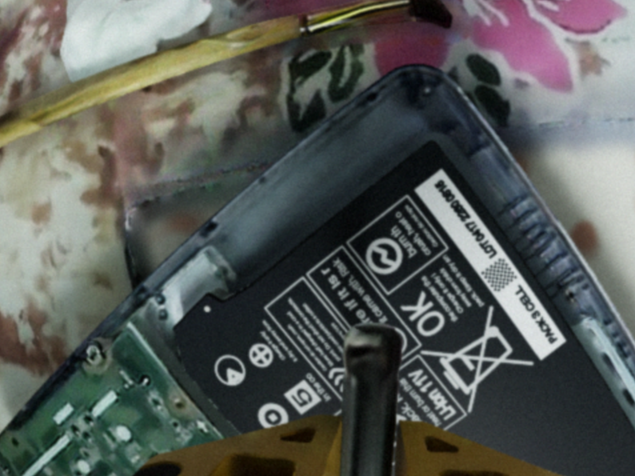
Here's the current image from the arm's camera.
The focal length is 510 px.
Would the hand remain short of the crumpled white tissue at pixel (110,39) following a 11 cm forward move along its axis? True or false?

false

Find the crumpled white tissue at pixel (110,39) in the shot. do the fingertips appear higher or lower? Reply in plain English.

The fingertips are lower in the shot.

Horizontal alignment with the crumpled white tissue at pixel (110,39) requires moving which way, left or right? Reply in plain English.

Relative to my fingers, the crumpled white tissue at pixel (110,39) is on my left.

